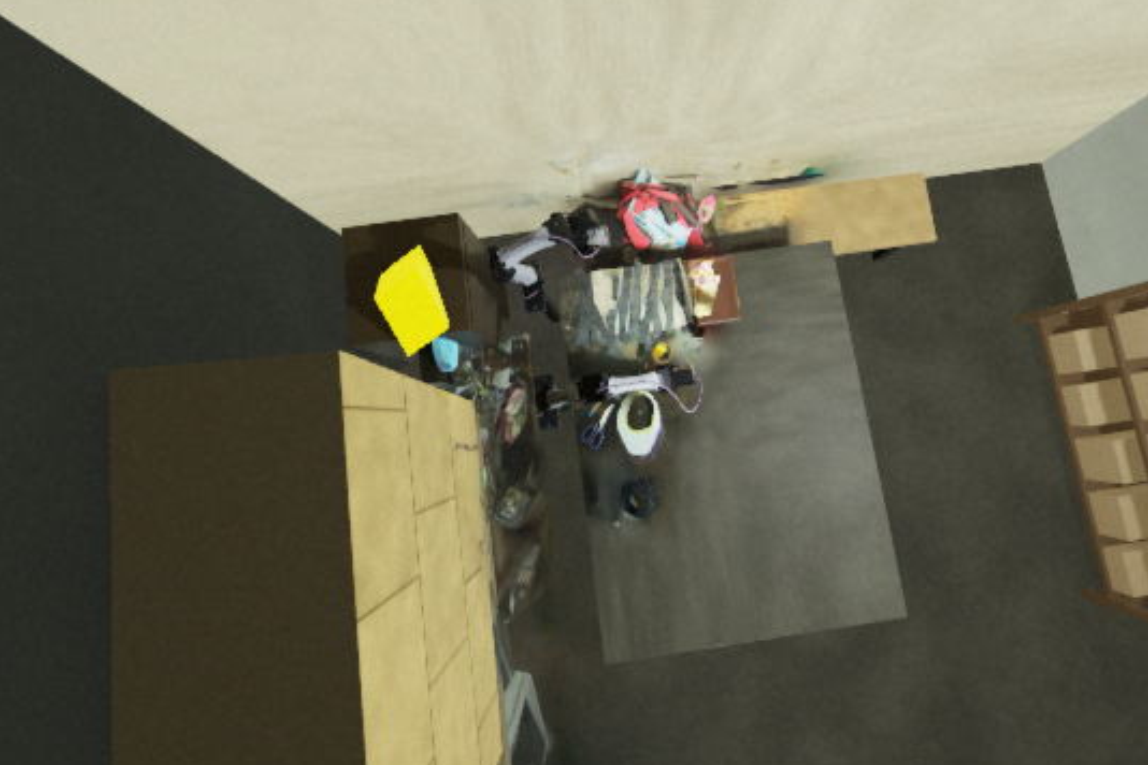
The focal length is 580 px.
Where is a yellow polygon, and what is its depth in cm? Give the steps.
Position in the image: (411, 286)
Opposite edges: (392, 264), (435, 336)
Size in pixels = sqrt((435 - 392)^2 + (336 - 264)^2) = 84 px
Physical size ≈ 31.5 cm
Distance from the camera = focal length * physical size / size in pixels = 580 * 31.5 / 84 = 217.5 cm
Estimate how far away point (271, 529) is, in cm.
130.1
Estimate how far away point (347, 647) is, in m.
1.265
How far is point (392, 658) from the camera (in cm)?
140.8
